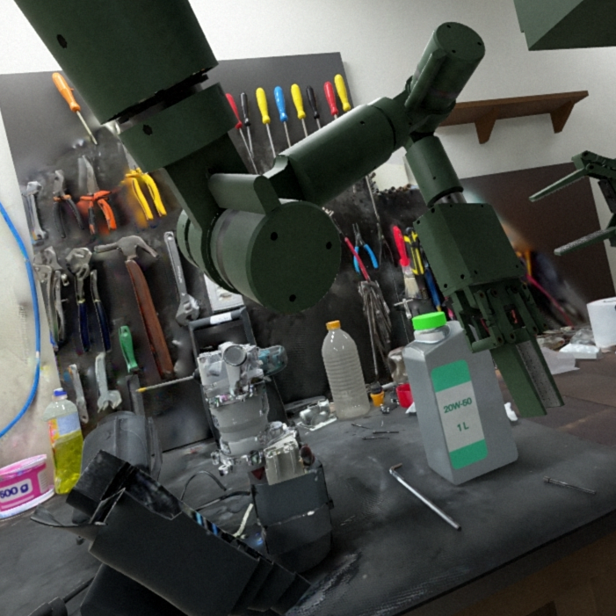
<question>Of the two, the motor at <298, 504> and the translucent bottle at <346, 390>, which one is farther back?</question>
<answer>The translucent bottle</answer>
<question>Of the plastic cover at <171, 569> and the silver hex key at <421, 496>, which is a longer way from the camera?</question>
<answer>The silver hex key</answer>
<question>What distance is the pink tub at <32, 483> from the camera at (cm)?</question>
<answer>70.1 centimeters</answer>
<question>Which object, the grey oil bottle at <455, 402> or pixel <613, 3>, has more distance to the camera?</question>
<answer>The grey oil bottle at <455, 402></answer>
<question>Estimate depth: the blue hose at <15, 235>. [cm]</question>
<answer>78.1 centimeters</answer>
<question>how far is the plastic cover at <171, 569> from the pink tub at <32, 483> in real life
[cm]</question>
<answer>63.8 centimeters</answer>
